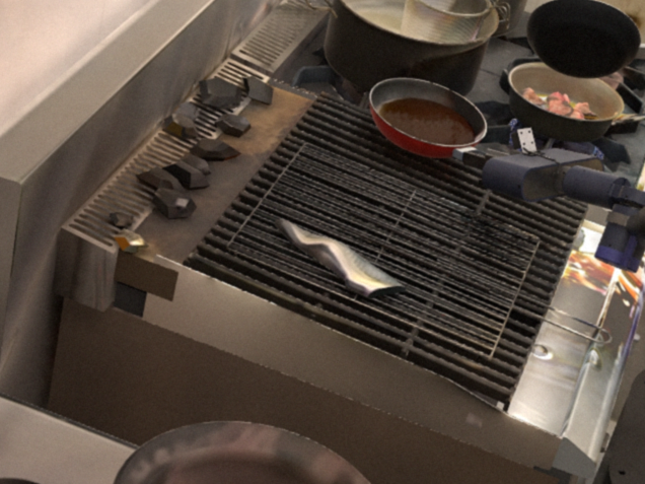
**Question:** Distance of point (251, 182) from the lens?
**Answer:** 2.33 metres

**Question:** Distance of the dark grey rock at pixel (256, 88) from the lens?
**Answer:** 2.56 metres

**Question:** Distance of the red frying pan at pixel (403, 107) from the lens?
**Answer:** 2.51 metres

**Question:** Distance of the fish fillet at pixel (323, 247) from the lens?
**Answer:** 2.18 metres

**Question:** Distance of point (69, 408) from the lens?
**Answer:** 2.30 metres

